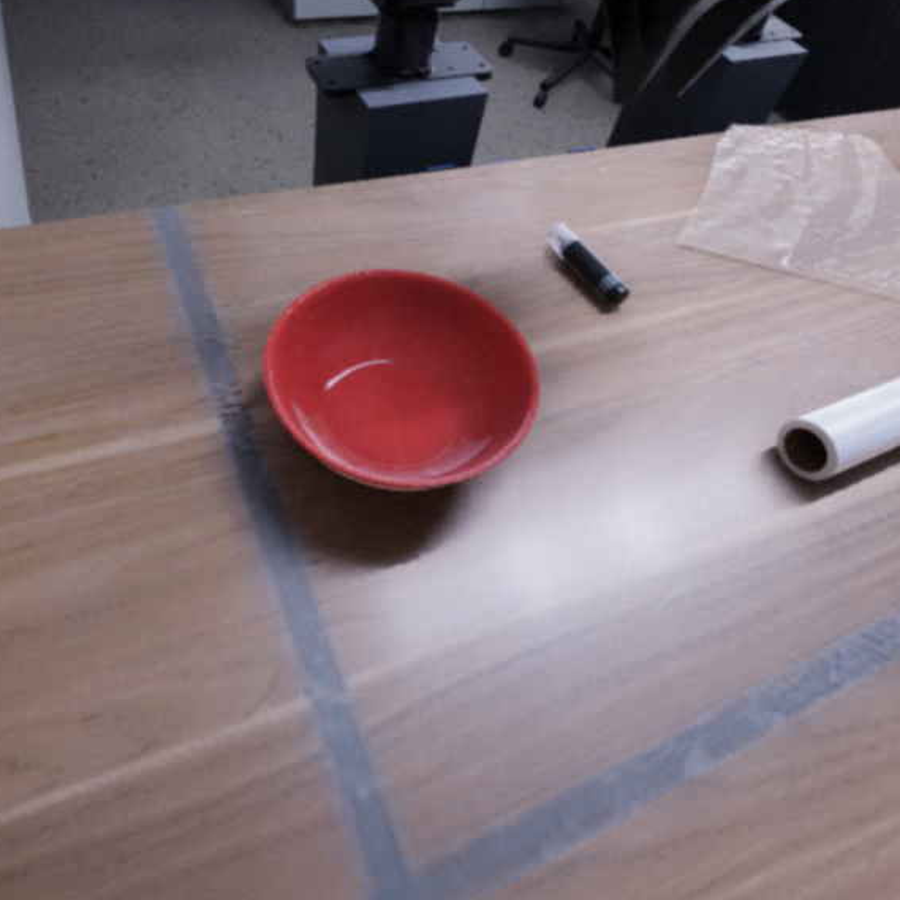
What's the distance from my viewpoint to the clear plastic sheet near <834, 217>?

64.5 cm

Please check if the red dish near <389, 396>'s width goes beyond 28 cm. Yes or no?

No

